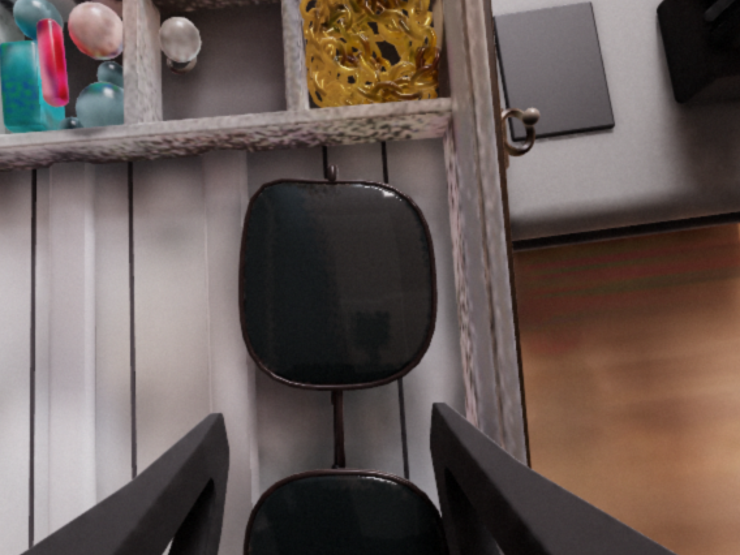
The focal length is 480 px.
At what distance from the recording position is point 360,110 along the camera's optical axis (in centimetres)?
13.3

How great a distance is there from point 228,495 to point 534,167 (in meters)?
0.692

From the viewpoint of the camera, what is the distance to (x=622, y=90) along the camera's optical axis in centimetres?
73.9

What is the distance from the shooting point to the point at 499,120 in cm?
15.3

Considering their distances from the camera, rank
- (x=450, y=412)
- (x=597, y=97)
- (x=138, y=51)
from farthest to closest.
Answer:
(x=597, y=97), (x=138, y=51), (x=450, y=412)

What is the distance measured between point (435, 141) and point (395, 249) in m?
0.045

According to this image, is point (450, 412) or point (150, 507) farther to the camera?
point (450, 412)

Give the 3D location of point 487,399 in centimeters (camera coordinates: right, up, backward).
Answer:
(2.9, -3.1, -12.3)

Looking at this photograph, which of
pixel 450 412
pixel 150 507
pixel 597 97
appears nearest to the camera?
pixel 150 507

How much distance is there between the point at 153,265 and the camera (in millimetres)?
143

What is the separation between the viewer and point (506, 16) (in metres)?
0.747

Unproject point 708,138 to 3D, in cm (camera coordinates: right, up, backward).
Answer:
(48.6, 19.9, -73.0)

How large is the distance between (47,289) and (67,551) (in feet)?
0.355

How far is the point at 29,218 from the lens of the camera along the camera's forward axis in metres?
0.145

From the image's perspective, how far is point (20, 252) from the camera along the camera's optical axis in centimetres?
14.4

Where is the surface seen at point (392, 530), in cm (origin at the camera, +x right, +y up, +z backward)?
(0.5, -6.0, -11.2)

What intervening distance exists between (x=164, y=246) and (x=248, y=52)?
6.7cm

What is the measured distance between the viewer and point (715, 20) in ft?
2.170

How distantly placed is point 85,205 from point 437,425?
121 millimetres

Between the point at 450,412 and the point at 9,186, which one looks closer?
the point at 450,412

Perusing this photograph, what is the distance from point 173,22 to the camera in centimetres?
14.0

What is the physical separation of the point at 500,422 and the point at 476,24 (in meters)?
0.106

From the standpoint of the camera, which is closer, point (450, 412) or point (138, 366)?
point (450, 412)
